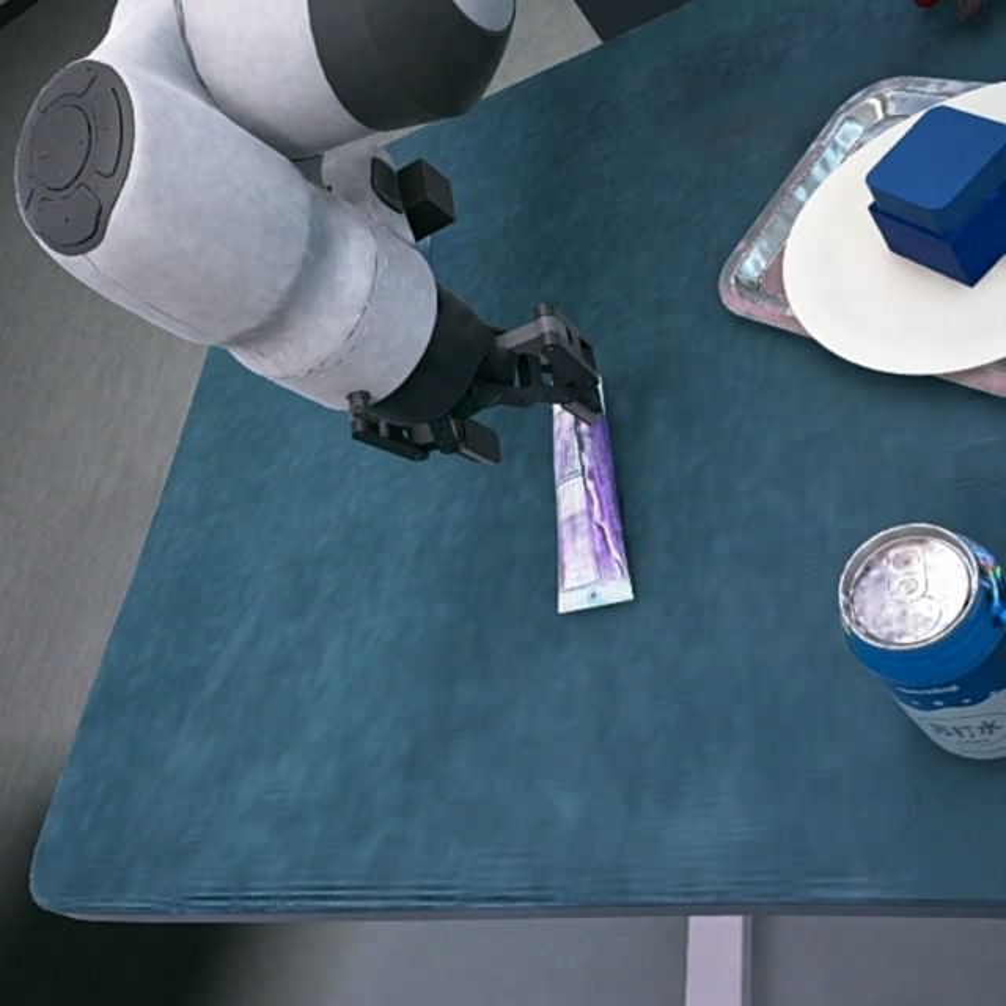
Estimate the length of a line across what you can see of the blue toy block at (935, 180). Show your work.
Physical span ~ 8.9 cm
Endpoints: (935, 107), (935, 271)
Span in pixels = 271 - 107 = 164 px
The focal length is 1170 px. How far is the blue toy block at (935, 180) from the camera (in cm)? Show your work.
Distance from the camera = focal length * physical span / span in pixels = 1170 * 8.9 / 164 = 63.5 cm
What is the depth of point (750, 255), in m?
0.75
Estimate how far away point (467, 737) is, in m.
0.70
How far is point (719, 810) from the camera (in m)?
0.58
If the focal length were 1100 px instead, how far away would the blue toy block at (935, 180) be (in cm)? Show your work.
Distance from the camera = focal length * physical span / span in pixels = 1100 * 8.9 / 164 = 59.7 cm
